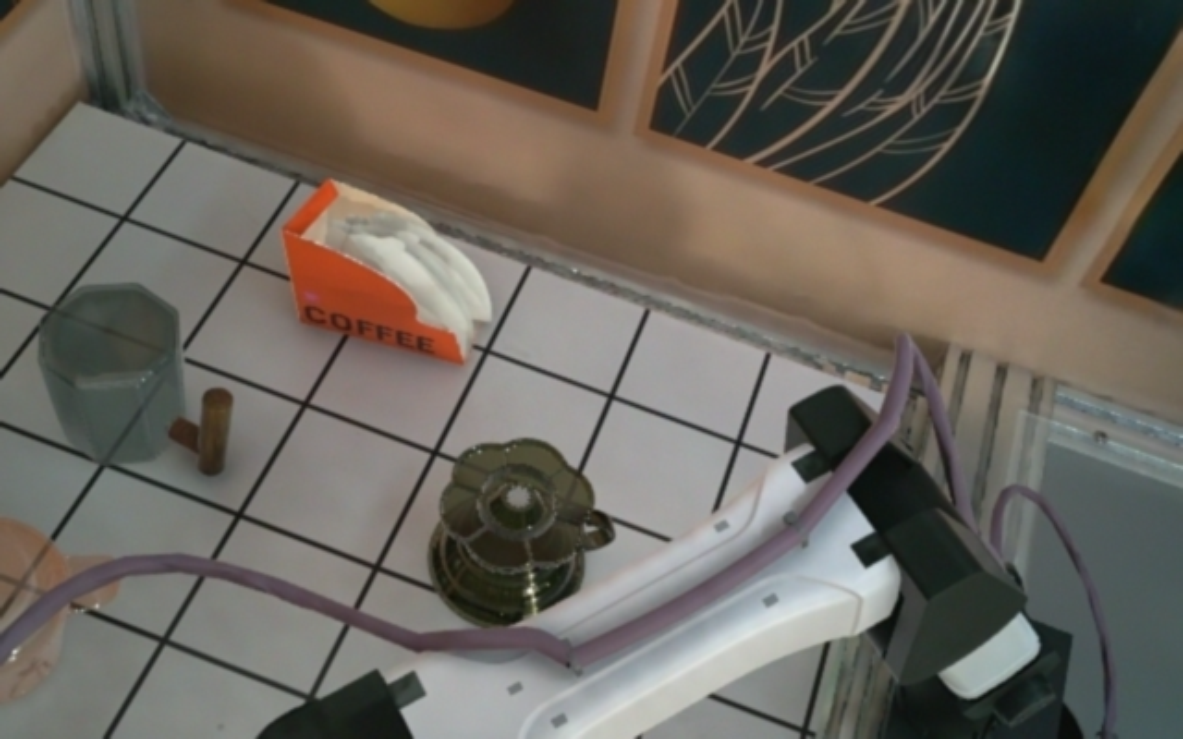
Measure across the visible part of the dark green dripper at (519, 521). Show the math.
Actual span ≈ 12.5 cm
Edges: (429, 567), (591, 486)
Span in pixels = √((591 − 429)² + (567 − 486)²) = 181 px
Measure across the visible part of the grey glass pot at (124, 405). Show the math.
Actual span ≈ 12.1 cm
Edges: (126, 463), (144, 288)
Span in pixels = √((144 − 126)² + (463 − 288)²) = 176 px
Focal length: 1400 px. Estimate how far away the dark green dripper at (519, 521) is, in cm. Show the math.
Distance from the camera = focal length × actual span ÷ span in pixels = 1400 × 12.5 ÷ 181 = 96.7 cm
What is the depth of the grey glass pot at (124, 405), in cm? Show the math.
Distance from the camera = focal length × actual span ÷ span in pixels = 1400 × 12.1 ÷ 176 = 96.2 cm
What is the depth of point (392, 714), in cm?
48.4
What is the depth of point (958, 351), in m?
1.122
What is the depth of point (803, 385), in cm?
107.6
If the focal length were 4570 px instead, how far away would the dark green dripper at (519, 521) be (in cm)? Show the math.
Distance from the camera = focal length × actual span ÷ span in pixels = 4570 × 12.5 ÷ 181 = 315.6 cm
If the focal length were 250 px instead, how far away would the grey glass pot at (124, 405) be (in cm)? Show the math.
Distance from the camera = focal length × actual span ÷ span in pixels = 250 × 12.1 ÷ 176 = 17.2 cm
